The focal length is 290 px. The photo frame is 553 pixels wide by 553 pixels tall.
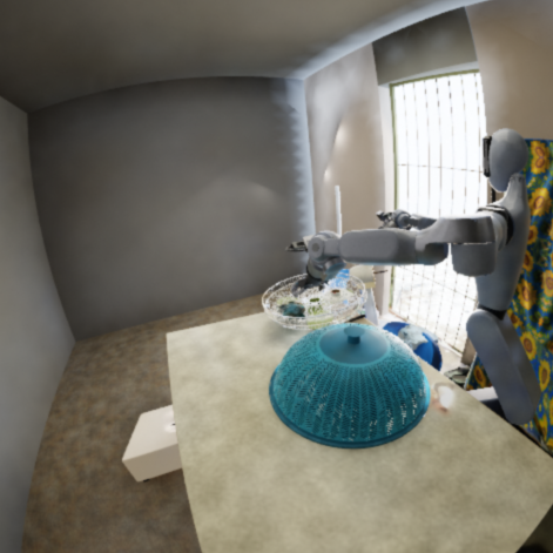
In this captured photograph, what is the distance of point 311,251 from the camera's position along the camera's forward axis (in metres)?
0.700

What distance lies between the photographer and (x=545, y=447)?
79.7cm

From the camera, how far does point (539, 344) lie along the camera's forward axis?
3.039 ft

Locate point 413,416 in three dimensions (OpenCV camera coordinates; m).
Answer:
(0.348, 0.345, 0.611)

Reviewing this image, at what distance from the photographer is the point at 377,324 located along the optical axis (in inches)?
61.46

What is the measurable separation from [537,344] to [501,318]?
16.93 inches

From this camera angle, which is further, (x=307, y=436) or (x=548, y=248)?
(x=548, y=248)

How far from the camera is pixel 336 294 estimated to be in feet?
3.815

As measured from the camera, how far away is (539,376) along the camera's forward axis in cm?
91.7

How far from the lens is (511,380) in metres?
0.770

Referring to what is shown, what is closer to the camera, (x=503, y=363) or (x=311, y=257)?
(x=311, y=257)

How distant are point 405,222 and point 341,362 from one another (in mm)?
791

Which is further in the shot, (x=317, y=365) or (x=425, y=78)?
(x=425, y=78)

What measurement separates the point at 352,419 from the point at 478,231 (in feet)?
1.535

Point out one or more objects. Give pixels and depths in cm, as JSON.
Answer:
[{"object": "teal plastic food cover", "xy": [379, 370], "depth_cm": 62.7}]

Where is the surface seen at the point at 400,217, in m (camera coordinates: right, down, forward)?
(0.538, -0.264, 1.168)

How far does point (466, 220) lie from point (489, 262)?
0.085 metres

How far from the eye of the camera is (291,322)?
3.775 ft
